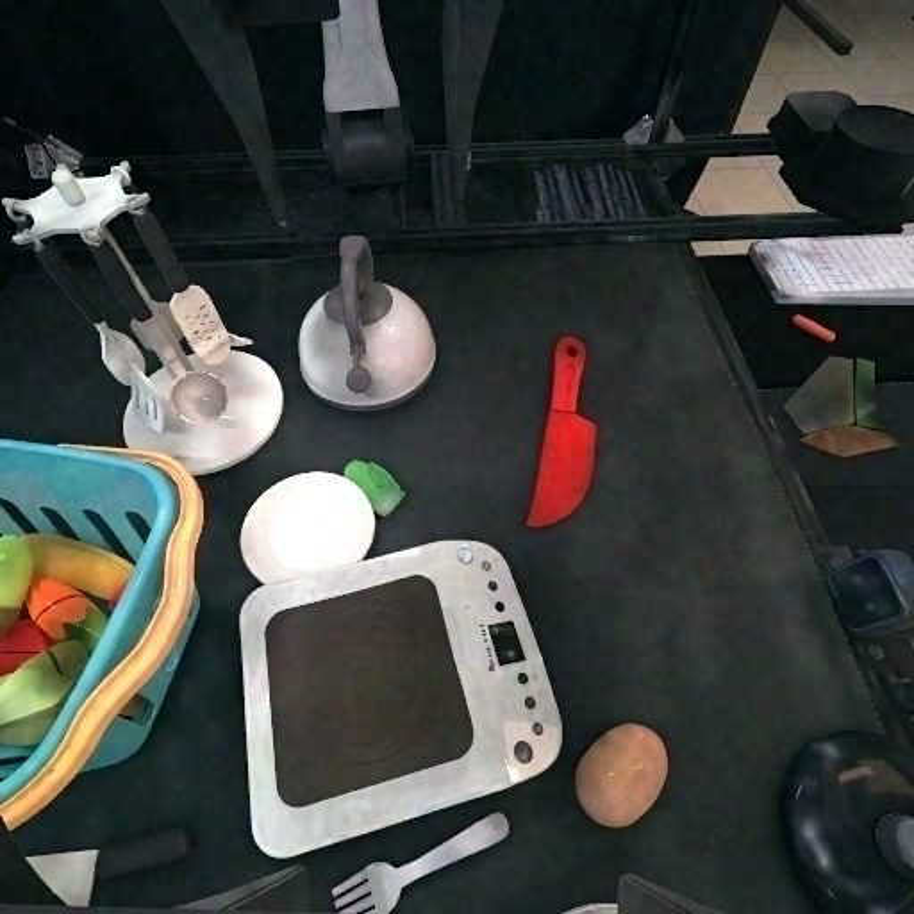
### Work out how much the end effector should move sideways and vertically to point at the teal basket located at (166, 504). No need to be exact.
left 16 cm and up 4 cm

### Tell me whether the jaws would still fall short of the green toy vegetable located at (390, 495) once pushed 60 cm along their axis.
no

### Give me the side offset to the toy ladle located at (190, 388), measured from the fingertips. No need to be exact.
left 21 cm

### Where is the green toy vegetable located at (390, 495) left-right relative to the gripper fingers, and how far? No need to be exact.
left 6 cm

